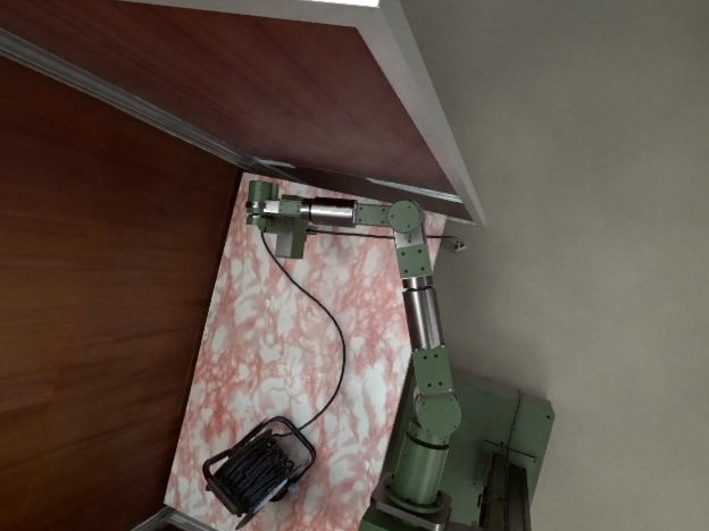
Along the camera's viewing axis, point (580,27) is 202 centimetres out.
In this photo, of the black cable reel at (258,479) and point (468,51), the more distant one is point (468,51).
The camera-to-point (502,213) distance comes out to 208 centimetres.
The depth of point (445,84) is 217 centimetres.
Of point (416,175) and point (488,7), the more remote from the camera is point (488,7).
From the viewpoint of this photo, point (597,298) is 197 centimetres away.
